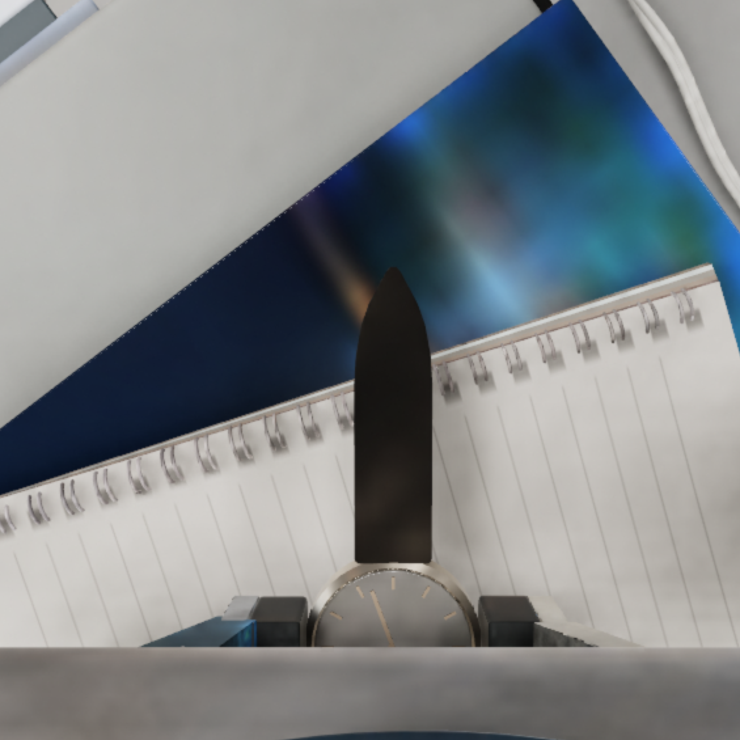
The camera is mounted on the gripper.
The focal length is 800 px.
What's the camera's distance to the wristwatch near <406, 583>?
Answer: approximately 15.4 centimeters
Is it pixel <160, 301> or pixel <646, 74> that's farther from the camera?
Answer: pixel <646, 74>
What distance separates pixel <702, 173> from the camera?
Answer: approximately 33.7 centimeters
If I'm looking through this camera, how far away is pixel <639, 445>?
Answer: approximately 18.9 centimeters
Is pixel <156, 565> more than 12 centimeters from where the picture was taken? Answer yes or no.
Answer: yes
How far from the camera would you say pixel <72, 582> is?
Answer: approximately 19.2 centimeters
